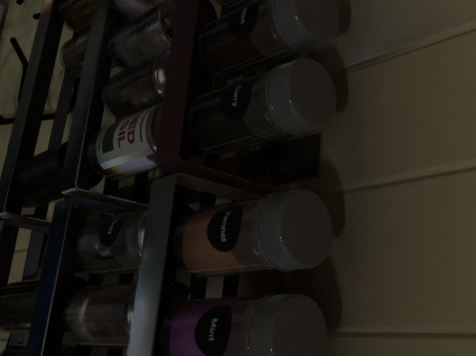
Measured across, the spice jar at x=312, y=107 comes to 4.2 centimetres.
